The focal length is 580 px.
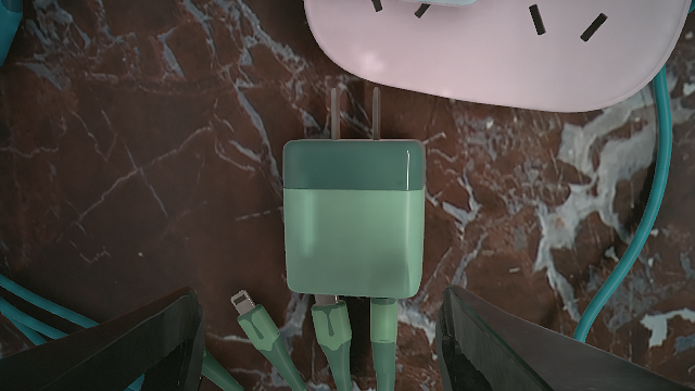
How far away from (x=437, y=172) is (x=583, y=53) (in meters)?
0.059

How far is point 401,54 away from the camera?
15.4 cm

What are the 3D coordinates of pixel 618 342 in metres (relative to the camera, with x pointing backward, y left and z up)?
(-0.187, -0.087, -0.047)

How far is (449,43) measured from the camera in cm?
15.2

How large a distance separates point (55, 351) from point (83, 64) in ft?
0.472

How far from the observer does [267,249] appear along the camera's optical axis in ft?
0.671

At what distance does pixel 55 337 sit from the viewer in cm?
22.2

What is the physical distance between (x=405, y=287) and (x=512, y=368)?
0.276ft

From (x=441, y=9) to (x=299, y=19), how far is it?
56 mm

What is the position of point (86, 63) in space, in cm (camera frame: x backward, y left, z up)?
(-20.5, 9.2, 4.7)

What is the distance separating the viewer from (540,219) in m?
0.185

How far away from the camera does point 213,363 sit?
0.210 metres

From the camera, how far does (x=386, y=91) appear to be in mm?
187

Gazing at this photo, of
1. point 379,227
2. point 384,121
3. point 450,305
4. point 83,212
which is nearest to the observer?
point 450,305

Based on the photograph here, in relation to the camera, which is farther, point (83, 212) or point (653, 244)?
point (83, 212)

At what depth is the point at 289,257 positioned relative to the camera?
17.4 centimetres
